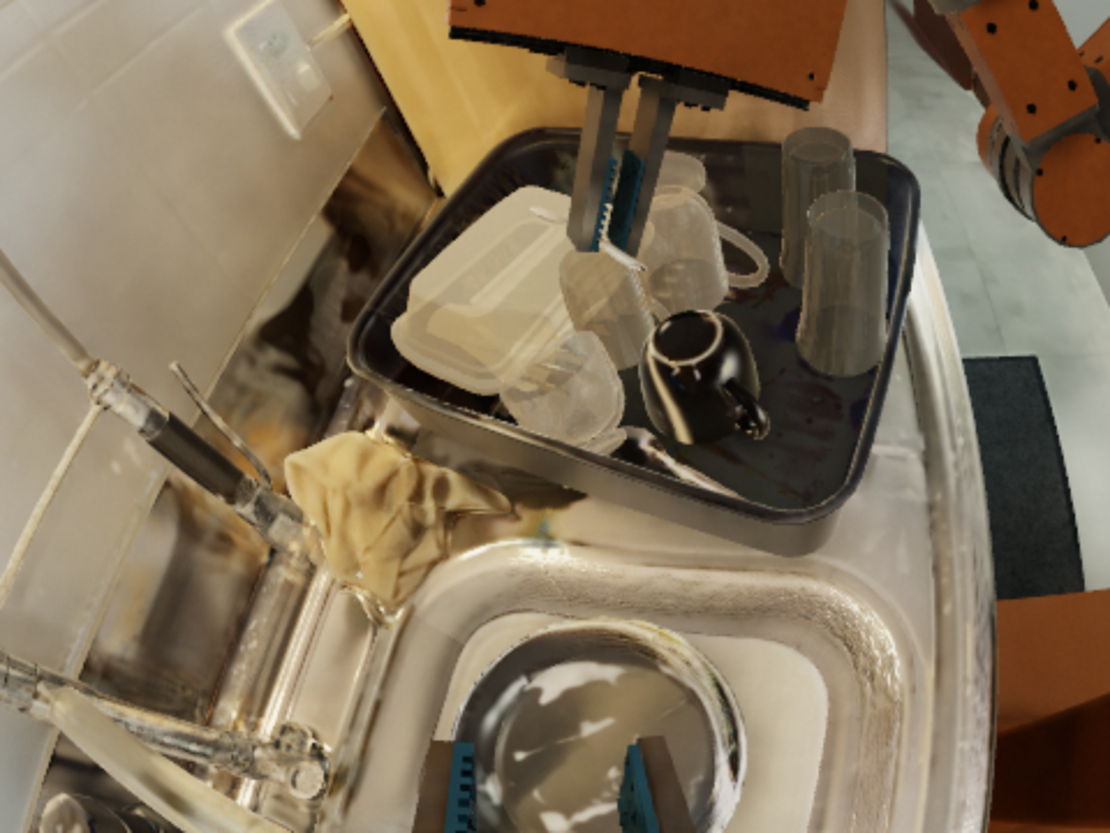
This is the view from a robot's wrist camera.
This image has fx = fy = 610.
Q1. Grasp planning: width of the black mug at (704, 357)? Answer in a sentence.
A1. A gripper closing on the black mug at (704, 357) needs an opening of about 0.079 m.

Q2. The beige cloth and the black mug at (704, 357): which of them is farther from the lens? Answer in a sentence.
A2. Of the pair the beige cloth and the black mug at (704, 357), the one farther out is the beige cloth.

Q3. The clear drinking glass at (854, 290) and the tap at (172, 790): which one is nearer to the camera? Answer in a sentence.
A3. Checking the clear drinking glass at (854, 290) against the tap at (172, 790), the one with less depth is the tap.

